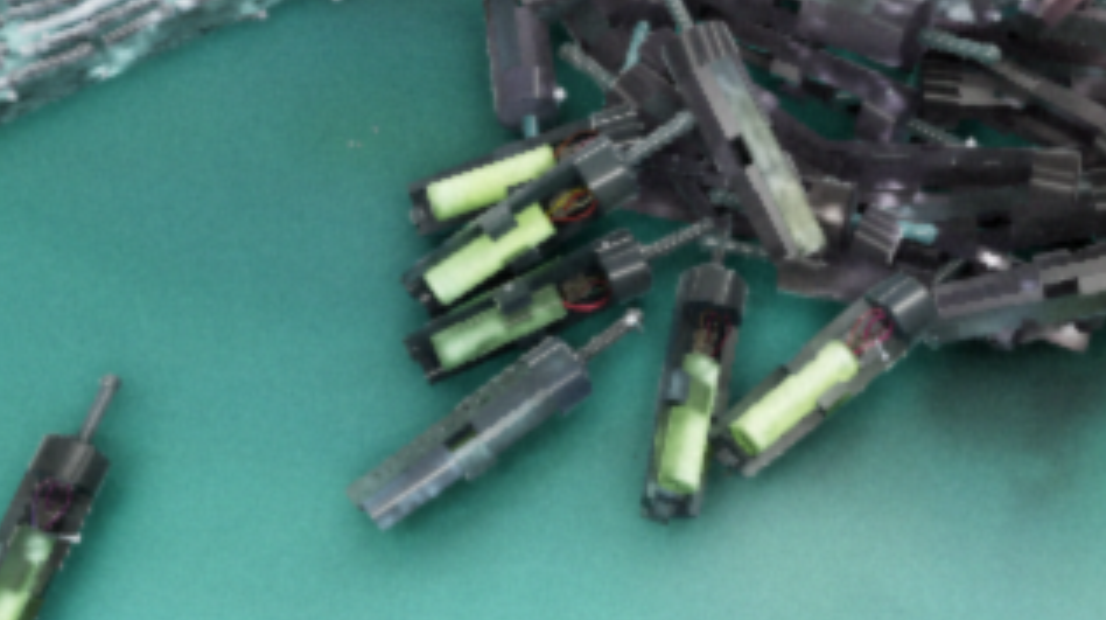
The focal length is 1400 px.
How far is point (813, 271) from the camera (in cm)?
52.6
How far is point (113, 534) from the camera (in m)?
0.534
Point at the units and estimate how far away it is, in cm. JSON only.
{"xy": [894, 299], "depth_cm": 51.1}
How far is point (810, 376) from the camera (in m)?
0.509
